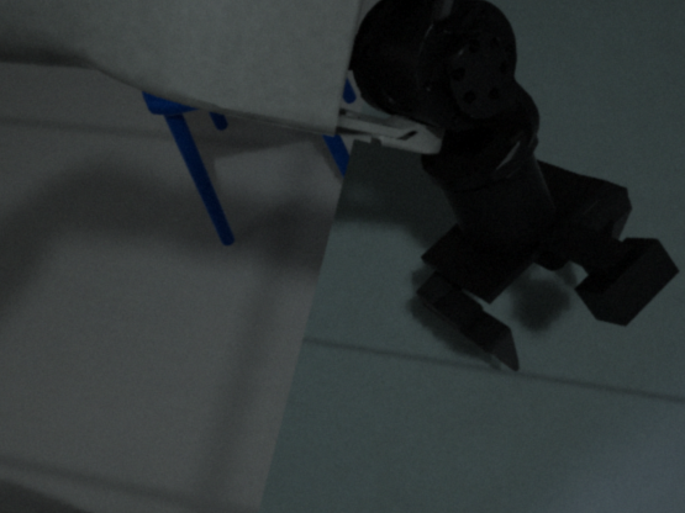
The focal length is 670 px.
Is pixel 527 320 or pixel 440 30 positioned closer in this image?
pixel 440 30

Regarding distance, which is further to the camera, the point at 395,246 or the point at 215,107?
the point at 395,246

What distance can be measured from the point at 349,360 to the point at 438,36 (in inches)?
12.53

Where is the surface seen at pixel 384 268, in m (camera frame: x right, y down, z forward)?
(0.037, 0.010, 0.588)

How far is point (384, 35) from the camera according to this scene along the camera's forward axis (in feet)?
1.081

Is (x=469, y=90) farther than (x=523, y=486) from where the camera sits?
No

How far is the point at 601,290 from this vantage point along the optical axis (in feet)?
1.070

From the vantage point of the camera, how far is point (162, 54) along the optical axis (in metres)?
0.296

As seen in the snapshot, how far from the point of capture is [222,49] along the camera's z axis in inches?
11.64

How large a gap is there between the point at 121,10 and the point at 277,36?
66mm

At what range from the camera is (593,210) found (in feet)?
1.316

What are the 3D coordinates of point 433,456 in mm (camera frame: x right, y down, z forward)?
(71, 155, 512)

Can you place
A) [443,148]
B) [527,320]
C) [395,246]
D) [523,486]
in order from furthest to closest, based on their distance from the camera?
[395,246], [527,320], [523,486], [443,148]

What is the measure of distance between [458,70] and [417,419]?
307 mm

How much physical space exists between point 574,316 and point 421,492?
18.7cm

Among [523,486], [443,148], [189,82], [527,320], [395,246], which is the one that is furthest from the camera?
[395,246]

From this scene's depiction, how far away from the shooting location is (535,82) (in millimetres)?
641

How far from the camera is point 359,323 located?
1.870 ft

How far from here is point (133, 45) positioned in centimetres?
29.5

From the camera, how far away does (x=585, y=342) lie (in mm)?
527

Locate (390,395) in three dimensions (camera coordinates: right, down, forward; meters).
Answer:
(0.039, 0.113, 0.539)

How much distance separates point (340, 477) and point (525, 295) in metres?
0.212

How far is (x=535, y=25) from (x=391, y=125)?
0.409 metres
